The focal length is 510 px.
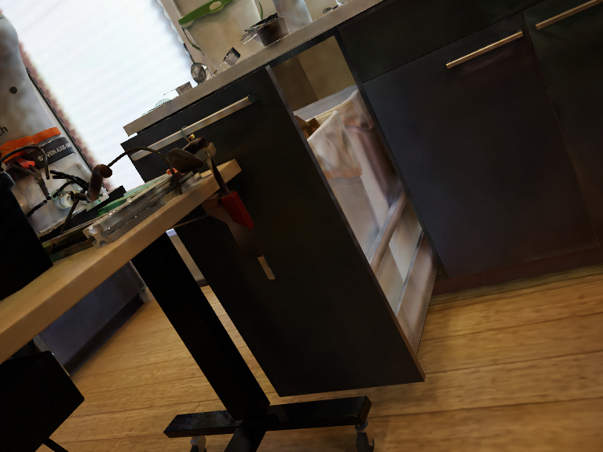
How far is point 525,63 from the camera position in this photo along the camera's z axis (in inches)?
46.14

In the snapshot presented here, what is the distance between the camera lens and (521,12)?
112.7cm

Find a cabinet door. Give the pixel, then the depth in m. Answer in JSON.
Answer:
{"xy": [477, 90], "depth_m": 1.236}

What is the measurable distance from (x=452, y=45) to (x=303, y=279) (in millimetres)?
651

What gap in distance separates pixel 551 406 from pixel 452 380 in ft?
0.828

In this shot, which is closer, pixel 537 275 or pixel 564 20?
pixel 564 20

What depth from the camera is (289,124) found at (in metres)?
0.971

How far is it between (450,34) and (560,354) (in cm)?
78.8

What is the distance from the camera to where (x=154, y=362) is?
7.315 ft

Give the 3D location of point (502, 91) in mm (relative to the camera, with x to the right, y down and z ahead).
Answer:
(478, -320, 1217)

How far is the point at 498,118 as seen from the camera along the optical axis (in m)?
1.250

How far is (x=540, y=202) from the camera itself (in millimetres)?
1312

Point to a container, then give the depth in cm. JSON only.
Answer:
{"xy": [283, 30], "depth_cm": 132.0}

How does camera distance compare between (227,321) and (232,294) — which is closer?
(232,294)

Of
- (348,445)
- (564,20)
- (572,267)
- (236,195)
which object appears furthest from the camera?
(572,267)

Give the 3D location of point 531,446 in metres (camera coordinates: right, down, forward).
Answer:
(0.457, 0.438, 1.021)

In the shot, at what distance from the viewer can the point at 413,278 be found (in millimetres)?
1349

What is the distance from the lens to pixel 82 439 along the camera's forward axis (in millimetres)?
1930

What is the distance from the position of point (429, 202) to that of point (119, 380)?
159.4cm
